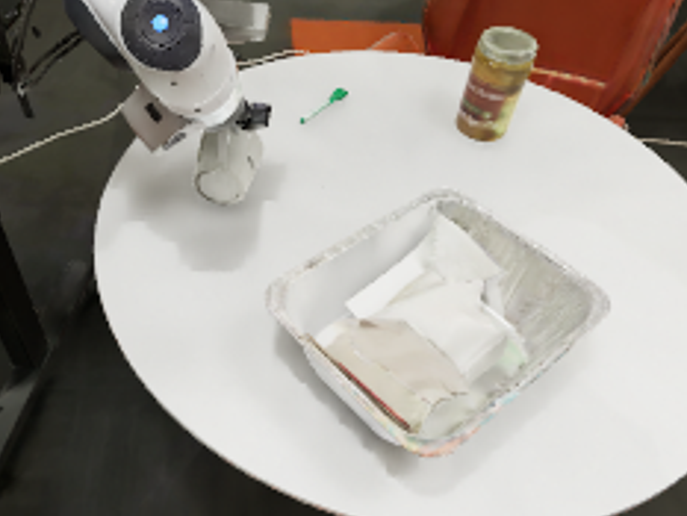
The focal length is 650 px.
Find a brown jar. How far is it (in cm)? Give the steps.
Pixel: (496, 104)
Endpoints: (479, 140), (502, 62)
Size in pixels = sqrt((502 - 479)**2 + (140 - 62)**2) = 81 px
Actual size ~ 13.0 cm
Distance from the camera = focal length * actual size / size in pixels = 650 * 13.0 / 81 = 104.3 cm
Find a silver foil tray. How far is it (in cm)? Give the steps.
Pixel: (546, 290)
Endpoints: (366, 224), (516, 395)
Size in pixels = sqrt((516 - 366)**2 + (395 - 224)**2) = 227 px
Actual size ~ 25.9 cm
Distance from the camera = focal length * actual size / size in pixels = 650 * 25.9 / 227 = 74.2 cm
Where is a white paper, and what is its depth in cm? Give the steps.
Pixel: (446, 284)
Endpoints: (398, 262), (497, 362)
Size in pixels = sqrt((497 - 398)**2 + (362 - 262)**2) = 141 px
Actual size ~ 16.9 cm
Distance from the camera = focal length * actual size / size in pixels = 650 * 16.9 / 141 = 77.9 cm
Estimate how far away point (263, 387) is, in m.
0.740
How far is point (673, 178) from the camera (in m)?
1.025
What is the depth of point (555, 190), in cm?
99.2
